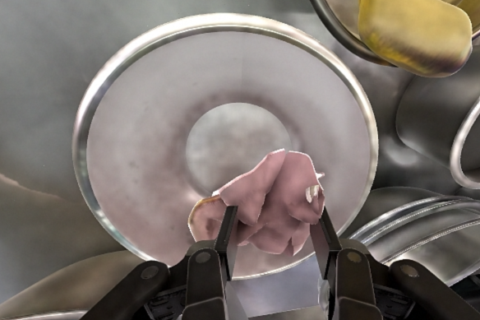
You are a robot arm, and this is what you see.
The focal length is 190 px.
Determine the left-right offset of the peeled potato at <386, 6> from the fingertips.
right: 5.6 centimeters
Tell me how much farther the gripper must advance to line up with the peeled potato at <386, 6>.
around 3.0 centimeters
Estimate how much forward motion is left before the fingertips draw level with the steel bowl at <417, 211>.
around 4.7 centimeters
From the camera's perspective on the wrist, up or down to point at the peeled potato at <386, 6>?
up
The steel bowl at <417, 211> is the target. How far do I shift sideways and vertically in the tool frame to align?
right: 13.5 centimeters, down: 3.2 centimeters
